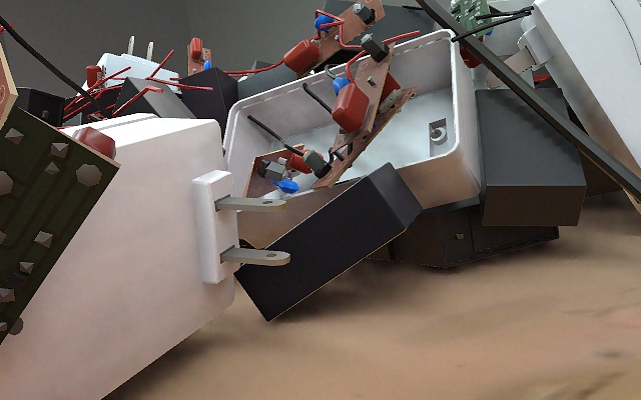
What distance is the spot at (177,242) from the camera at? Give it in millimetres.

162 millimetres.

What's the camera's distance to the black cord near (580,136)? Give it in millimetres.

207 millimetres.

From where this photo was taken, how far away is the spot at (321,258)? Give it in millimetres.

190 millimetres.

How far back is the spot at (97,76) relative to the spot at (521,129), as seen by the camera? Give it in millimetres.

196 millimetres.

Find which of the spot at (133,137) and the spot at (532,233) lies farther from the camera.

The spot at (532,233).

